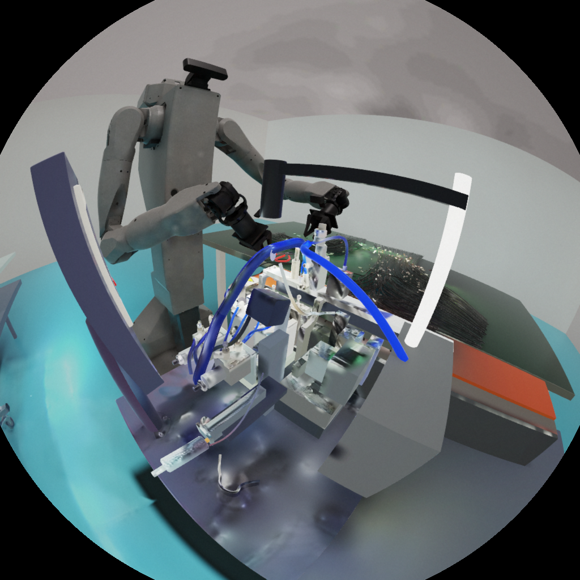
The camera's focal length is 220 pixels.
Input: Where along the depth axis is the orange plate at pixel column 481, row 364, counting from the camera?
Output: 380mm
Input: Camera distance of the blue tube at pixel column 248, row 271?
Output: 328mm
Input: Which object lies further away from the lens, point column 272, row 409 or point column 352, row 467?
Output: point column 272, row 409
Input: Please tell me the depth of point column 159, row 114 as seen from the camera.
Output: 469mm
